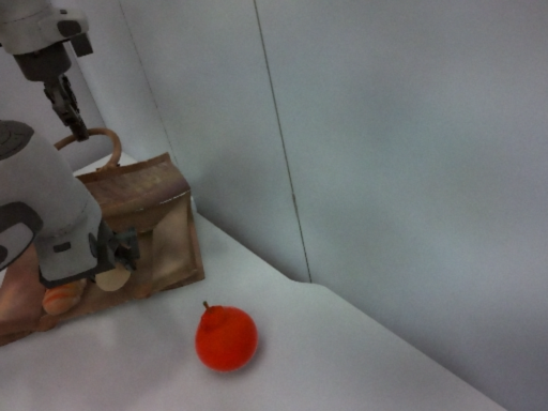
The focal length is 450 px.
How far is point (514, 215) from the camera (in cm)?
36.1
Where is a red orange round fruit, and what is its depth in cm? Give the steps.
Position in the image: (219, 335)
Edges: (219, 371), (233, 307)
Apparent size = sqrt((233 - 219)^2 + (371 - 307)^2) = 66 px
Physical size: about 8.3 cm
Depth = focal length * physical size / apparent size = 450 * 8.3 / 66 = 56.6 cm
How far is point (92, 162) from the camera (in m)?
1.255
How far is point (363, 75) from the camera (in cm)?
41.4
